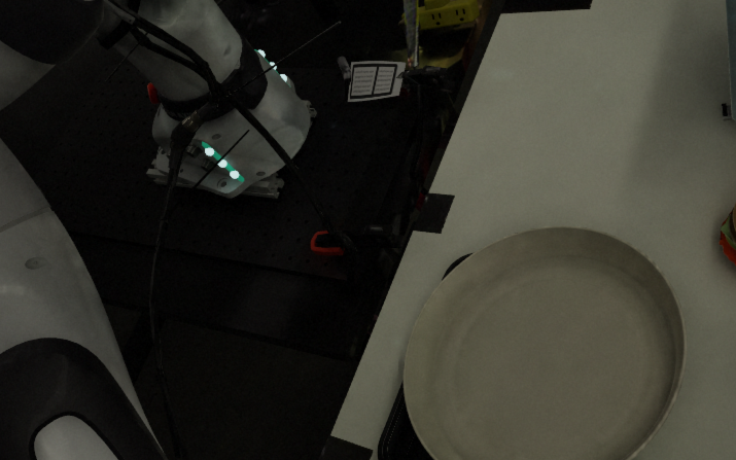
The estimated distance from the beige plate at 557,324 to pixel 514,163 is 0.221 m.
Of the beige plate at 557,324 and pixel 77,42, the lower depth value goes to pixel 77,42.
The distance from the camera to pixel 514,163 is 0.849 m.
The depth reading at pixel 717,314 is 0.677 m.
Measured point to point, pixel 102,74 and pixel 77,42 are 0.896 m apart.
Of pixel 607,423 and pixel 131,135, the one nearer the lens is pixel 607,423.
